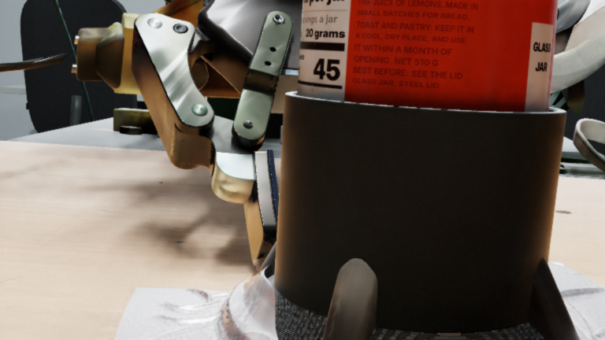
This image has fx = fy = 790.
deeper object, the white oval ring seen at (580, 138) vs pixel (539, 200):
The white oval ring seen at (580, 138)
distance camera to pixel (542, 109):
20.9 centimeters
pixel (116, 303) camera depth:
24.1 centimeters
